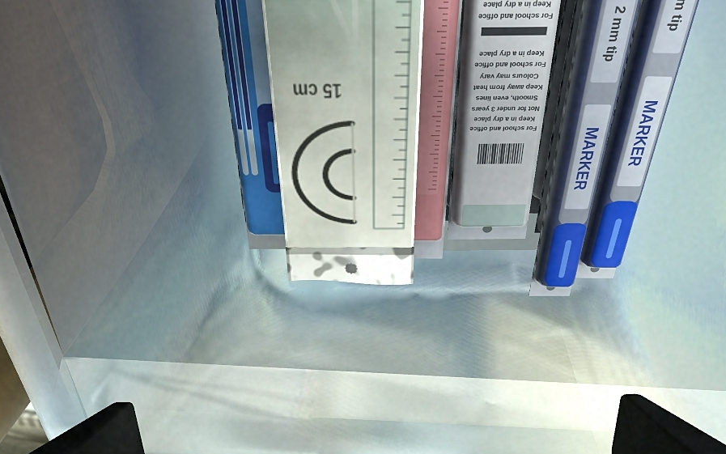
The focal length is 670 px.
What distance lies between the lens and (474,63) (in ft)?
0.967

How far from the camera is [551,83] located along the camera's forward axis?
1.153 ft

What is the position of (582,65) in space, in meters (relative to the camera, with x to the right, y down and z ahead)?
(0.099, -0.073, 0.299)

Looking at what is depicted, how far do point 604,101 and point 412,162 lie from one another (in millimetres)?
93

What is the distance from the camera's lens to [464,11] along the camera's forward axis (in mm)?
292

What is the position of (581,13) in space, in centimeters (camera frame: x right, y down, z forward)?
(9.7, -9.4, 29.4)

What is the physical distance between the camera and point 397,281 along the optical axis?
34.0 centimetres

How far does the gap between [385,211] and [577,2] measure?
5.20 inches

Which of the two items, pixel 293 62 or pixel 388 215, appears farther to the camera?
pixel 388 215

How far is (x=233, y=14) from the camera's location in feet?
0.931

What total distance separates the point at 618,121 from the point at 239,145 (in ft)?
0.597

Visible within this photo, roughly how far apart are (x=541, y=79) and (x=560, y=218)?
0.262ft

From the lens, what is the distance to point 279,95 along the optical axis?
0.935 feet

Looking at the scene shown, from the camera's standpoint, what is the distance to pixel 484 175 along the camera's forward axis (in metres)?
0.328

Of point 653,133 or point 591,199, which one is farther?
point 591,199

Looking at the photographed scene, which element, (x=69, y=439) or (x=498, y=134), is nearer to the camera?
(x=69, y=439)

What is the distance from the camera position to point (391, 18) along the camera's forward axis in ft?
0.869
